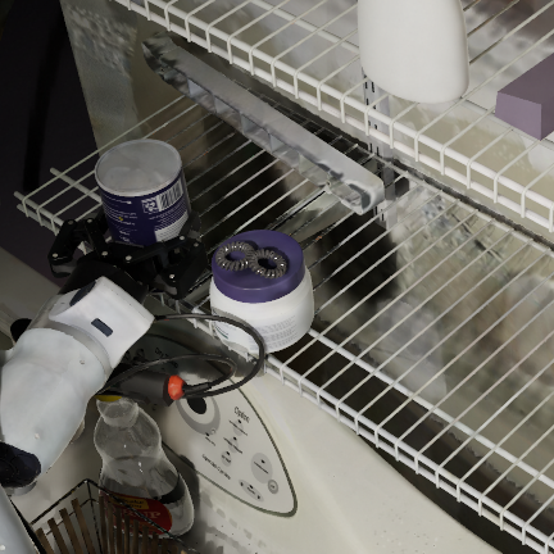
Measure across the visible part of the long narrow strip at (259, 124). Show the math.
True size ≈ 4.6 cm
Opposite edges: (250, 139), (272, 107)
Size in the image = sqrt((272 - 250)^2 + (139 - 107)^2) = 39 px
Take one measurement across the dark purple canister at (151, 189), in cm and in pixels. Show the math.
True size ≈ 8.4 cm
Opposite edges: (102, 202), (185, 181)
Size in the image = sqrt((185 - 102)^2 + (202 - 181)^2) = 86 px
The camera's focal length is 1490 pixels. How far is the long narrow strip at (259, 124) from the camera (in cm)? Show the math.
Distance from the camera = focal length * true size / size in the image = 1490 * 4.6 / 39 = 175.7 cm
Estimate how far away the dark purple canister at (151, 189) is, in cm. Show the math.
Distance from the camera = focal length * true size / size in the image = 1490 * 8.4 / 86 = 145.5 cm
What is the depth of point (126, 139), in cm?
212.7
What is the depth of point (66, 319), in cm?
135.8
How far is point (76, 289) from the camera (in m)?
1.401
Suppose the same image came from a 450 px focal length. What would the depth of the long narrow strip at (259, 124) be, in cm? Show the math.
Distance from the camera = focal length * true size / size in the image = 450 * 4.6 / 39 = 53.1 cm
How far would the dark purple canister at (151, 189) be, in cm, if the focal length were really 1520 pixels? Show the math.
Distance from the camera = focal length * true size / size in the image = 1520 * 8.4 / 86 = 148.5 cm
